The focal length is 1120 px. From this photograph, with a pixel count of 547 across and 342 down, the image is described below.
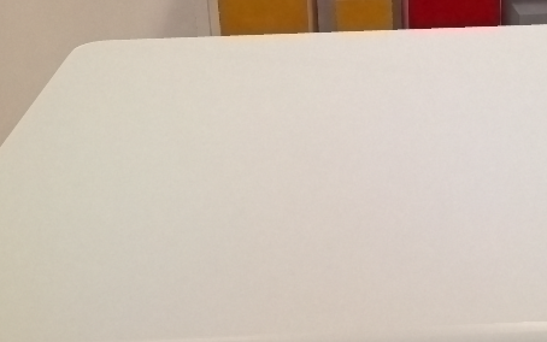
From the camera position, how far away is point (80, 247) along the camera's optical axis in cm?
17.8

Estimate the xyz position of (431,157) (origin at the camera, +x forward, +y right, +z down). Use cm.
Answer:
(20.0, 2.8, -0.2)

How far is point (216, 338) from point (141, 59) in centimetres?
12.4

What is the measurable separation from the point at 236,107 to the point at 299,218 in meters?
0.054

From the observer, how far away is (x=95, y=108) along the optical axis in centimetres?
23.5

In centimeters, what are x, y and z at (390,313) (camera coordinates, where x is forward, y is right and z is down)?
(15.2, 1.6, 1.9)

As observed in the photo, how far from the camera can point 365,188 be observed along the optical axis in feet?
0.623

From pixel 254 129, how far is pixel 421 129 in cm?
3.2

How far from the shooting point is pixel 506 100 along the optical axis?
22.4cm

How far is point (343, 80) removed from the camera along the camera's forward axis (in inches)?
9.50

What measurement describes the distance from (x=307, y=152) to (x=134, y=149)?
0.107 ft

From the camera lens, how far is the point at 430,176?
0.632 feet

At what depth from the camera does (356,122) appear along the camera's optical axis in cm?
21.8

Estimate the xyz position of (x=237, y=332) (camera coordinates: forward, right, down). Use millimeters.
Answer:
(151, -5, 22)

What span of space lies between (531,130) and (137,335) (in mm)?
91

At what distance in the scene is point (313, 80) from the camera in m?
0.242

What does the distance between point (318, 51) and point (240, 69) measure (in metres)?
0.020

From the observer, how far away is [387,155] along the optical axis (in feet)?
0.663

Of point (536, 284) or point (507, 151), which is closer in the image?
point (536, 284)
